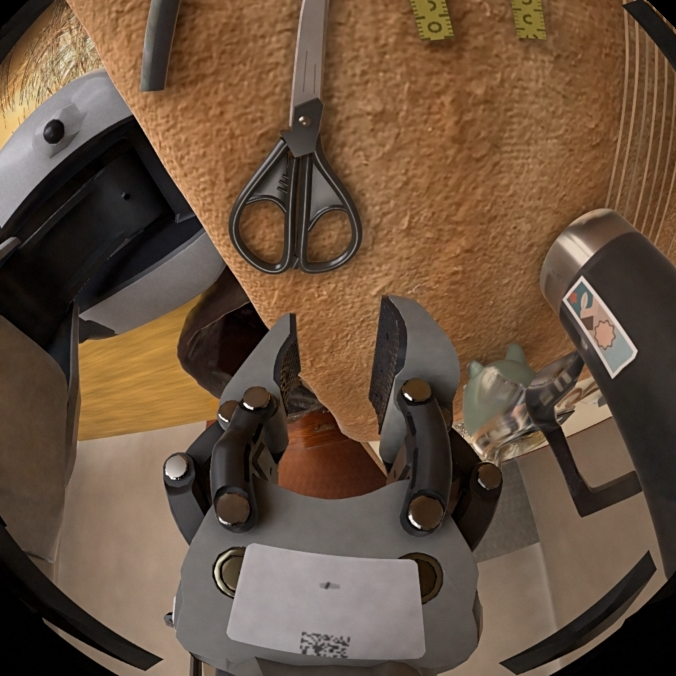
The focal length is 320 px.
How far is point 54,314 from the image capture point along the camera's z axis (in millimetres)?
440

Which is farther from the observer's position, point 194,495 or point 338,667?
point 194,495

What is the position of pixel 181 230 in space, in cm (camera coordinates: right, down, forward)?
(-33.6, -23.1, 59.6)

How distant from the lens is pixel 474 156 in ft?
0.43

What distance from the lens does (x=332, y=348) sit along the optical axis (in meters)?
0.24

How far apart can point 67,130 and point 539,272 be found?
689mm

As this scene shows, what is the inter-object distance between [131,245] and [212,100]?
0.77 m

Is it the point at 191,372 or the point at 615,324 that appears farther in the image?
the point at 191,372

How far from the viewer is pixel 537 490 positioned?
4.054 ft

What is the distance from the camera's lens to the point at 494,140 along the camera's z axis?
0.12m

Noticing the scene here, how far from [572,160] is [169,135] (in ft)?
0.71

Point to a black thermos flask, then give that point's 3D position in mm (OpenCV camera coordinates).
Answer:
(634, 337), at (154, 0, 113)

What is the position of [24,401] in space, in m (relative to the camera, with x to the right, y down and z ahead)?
(-0.271, 0.055, 0.172)

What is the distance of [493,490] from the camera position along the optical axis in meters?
0.07

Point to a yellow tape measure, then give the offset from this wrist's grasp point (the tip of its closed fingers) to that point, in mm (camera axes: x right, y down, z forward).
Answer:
(437,20), offset (40, -119, -58)

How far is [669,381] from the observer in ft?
0.30

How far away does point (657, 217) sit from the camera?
0.15 metres

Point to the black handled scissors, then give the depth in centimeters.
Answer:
[319,174], 13.0 centimeters

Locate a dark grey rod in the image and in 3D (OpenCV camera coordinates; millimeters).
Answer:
[162,45], at (-67, -112, 70)

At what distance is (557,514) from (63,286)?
184.9cm

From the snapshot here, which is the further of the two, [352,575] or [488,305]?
[488,305]

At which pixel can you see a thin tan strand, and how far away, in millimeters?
(629, 137), 108 millimeters
